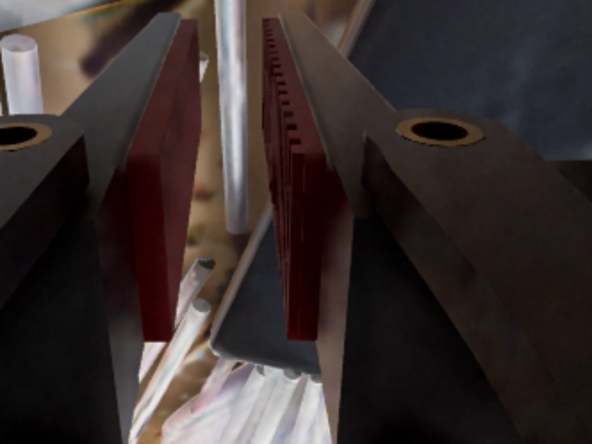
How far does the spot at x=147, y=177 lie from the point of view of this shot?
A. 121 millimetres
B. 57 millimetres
B
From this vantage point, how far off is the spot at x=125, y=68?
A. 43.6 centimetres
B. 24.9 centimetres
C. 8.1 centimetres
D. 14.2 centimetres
C
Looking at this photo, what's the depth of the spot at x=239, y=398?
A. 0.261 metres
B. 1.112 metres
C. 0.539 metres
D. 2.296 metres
A
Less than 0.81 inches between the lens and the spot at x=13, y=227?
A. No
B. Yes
A
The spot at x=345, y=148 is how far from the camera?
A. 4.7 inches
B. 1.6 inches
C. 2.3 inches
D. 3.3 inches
C
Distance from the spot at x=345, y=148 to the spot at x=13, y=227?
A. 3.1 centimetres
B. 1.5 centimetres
A
